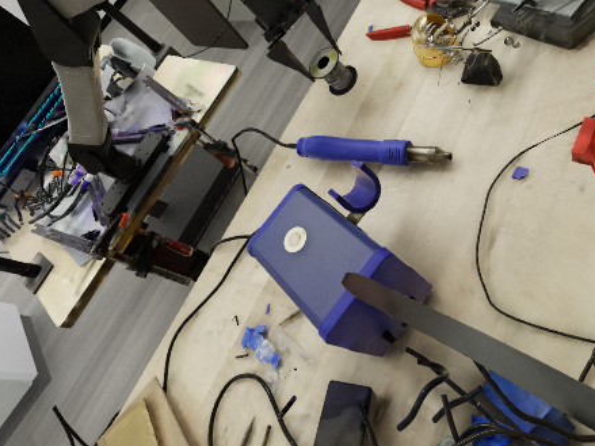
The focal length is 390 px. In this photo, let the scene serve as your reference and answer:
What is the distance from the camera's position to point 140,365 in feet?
6.966

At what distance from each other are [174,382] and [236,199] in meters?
1.577

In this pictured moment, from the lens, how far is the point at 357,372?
48.3 centimetres

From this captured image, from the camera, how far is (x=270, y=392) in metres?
0.533

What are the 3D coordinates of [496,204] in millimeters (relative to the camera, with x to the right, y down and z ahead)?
(241, -24, 444)

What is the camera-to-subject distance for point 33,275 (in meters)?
1.023

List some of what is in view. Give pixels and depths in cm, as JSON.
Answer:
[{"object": "solder wire spool", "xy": [338, 75], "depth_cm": 57.7}, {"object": "blue soldering station", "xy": [330, 246], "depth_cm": 39.4}]

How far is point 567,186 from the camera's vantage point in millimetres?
403

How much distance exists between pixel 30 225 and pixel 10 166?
193 mm

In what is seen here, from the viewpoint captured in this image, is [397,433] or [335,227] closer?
[335,227]

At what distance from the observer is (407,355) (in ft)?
1.489

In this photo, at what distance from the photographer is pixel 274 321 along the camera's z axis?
0.577m

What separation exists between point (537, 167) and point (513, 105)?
0.099 m

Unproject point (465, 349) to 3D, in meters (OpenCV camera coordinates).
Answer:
(0.075, 0.053, 0.174)

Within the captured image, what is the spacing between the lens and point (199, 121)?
93.3cm

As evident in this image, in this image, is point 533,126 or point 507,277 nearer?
point 507,277

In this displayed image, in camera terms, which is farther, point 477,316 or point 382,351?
point 382,351

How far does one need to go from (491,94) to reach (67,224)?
100.2cm
